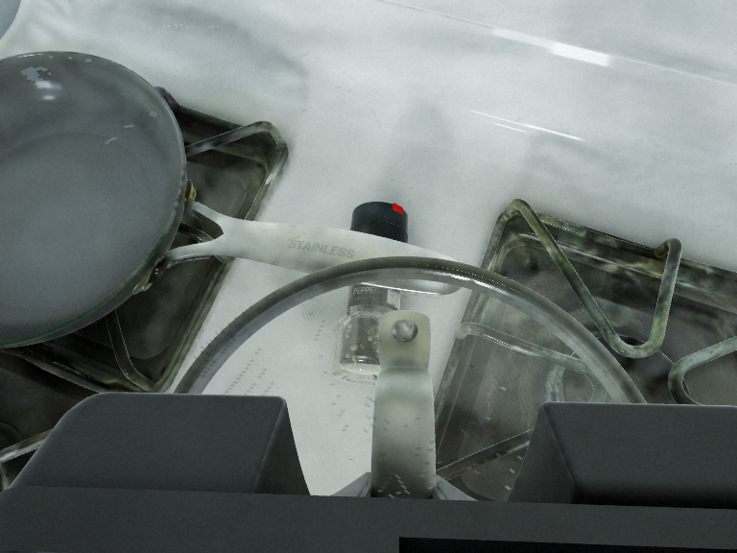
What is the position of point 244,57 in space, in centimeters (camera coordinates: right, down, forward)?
(-10.3, -18.2, 45.5)

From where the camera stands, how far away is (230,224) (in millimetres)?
300

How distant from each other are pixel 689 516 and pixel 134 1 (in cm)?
53.6

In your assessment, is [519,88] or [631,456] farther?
[519,88]

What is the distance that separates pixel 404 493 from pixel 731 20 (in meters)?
0.26

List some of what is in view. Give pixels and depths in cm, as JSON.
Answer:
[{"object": "grate", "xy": [74, 379], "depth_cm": 36.8}]

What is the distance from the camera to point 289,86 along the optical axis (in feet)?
1.48

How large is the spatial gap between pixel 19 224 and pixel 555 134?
380 mm

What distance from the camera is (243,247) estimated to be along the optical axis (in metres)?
0.29

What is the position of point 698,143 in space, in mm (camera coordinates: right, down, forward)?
(222, -90, 369)

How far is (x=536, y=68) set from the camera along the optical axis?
36.6 cm

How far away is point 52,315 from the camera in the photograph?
34.3 centimetres

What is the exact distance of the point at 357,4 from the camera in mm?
380

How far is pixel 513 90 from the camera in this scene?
389 millimetres

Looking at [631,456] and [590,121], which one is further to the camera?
[590,121]

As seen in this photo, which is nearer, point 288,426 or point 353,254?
point 288,426

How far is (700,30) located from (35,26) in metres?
0.52

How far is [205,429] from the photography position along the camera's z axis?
4.6 cm
